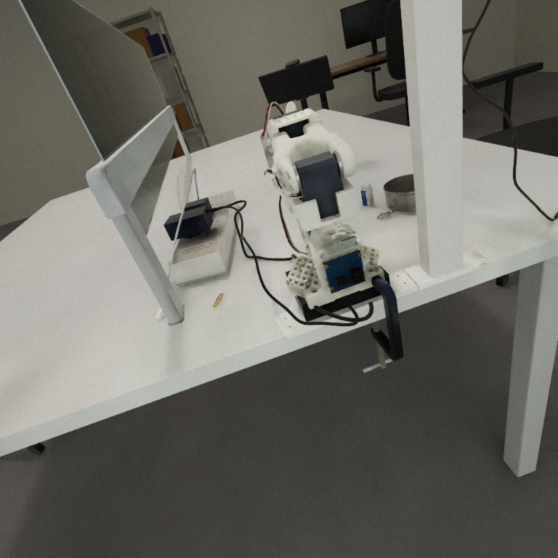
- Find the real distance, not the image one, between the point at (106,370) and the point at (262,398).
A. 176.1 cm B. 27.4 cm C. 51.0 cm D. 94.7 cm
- D. 94.7 cm
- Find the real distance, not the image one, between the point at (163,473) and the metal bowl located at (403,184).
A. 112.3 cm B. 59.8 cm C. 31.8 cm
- A. 112.3 cm
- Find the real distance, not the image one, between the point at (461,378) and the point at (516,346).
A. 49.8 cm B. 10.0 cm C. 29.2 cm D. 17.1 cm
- A. 49.8 cm
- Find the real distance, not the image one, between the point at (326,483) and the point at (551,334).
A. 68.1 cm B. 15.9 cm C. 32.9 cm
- A. 68.1 cm
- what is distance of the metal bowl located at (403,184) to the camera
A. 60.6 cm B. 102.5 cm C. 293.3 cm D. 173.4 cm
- A. 60.6 cm
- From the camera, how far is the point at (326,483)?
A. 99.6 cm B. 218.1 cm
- A. 99.6 cm
